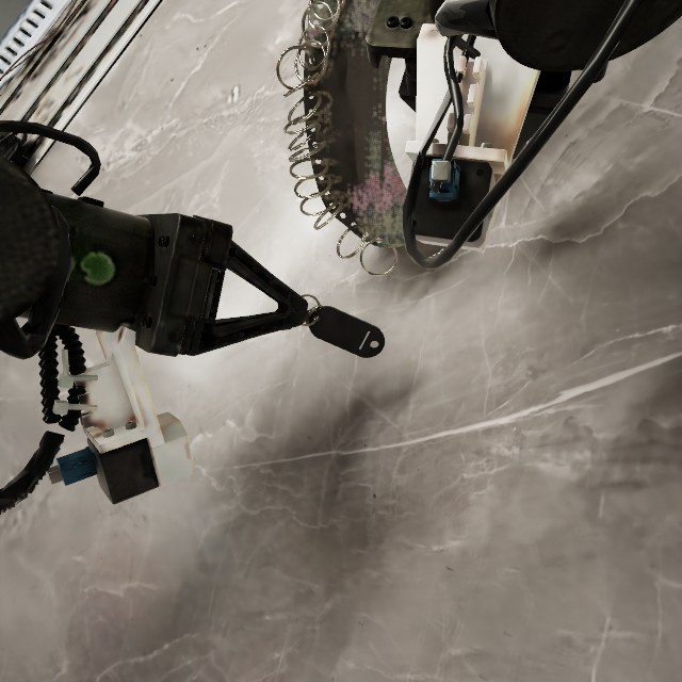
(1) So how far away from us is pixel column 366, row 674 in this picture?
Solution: The scene depth at pixel column 366, row 674 is 39.4 cm.
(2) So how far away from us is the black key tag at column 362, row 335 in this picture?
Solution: The scene depth at the black key tag at column 362, row 335 is 39.4 cm.
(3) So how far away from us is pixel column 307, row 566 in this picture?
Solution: The scene depth at pixel column 307, row 566 is 41.8 cm.
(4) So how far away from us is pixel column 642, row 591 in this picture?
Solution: The scene depth at pixel column 642, row 591 is 35.9 cm.
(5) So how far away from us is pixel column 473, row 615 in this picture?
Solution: The scene depth at pixel column 473, row 615 is 38.2 cm.
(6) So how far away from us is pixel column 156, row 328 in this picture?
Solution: The scene depth at pixel column 156, row 328 is 28.7 cm.
